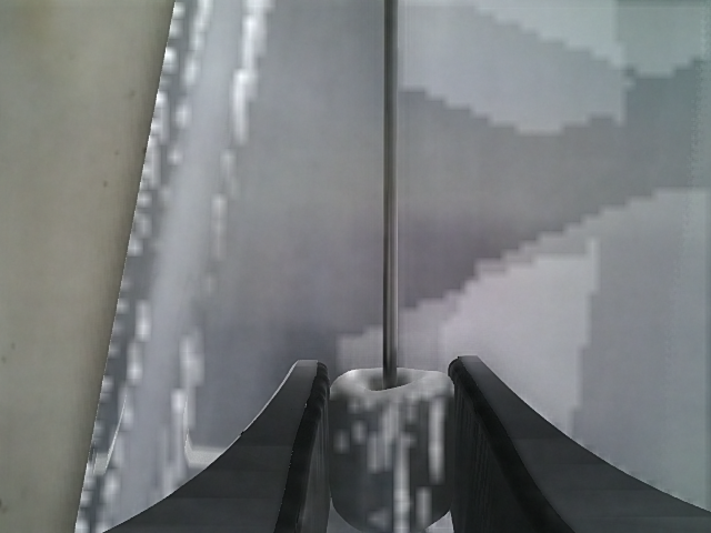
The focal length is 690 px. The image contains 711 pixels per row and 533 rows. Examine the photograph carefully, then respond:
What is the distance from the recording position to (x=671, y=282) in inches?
5.97

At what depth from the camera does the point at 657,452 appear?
152 millimetres

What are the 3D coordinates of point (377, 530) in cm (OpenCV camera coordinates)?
(0.3, 4.3, 11.1)

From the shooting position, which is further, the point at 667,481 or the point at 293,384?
the point at 667,481

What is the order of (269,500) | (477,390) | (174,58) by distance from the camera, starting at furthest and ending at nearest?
(174,58)
(477,390)
(269,500)

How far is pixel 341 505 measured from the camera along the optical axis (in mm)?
116

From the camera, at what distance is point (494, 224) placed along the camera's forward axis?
153 millimetres

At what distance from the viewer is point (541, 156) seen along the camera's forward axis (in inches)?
6.00

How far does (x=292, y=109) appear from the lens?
15.5 cm

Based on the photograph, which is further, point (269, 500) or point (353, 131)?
point (353, 131)

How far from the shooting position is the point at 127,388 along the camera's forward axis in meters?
0.148

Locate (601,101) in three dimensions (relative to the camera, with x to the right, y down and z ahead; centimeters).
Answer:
(5.4, -3.6, 15.2)

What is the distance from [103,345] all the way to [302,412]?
0.258 ft

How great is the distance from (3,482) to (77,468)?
0.059 ft

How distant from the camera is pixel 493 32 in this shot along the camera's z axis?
15.3cm

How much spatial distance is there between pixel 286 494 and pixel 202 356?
0.083 meters

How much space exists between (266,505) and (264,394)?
82mm
